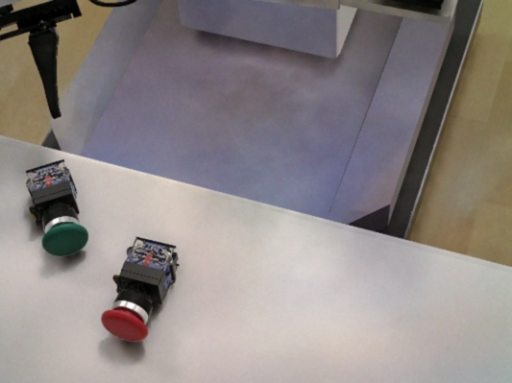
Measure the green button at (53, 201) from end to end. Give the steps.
Real size ~ 8.2 cm
Edge pixels: (42, 165), (70, 255)
Apparent size = sqrt((70 - 42)**2 + (255 - 165)**2) = 94 px
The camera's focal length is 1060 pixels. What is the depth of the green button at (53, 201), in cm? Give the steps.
Depth = focal length * real size / apparent size = 1060 * 8.2 / 94 = 92.5 cm
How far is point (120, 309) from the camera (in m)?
0.80
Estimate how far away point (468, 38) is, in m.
1.73
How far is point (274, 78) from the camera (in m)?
1.64
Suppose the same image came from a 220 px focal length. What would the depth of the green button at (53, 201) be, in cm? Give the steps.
Depth = focal length * real size / apparent size = 220 * 8.2 / 94 = 19.2 cm
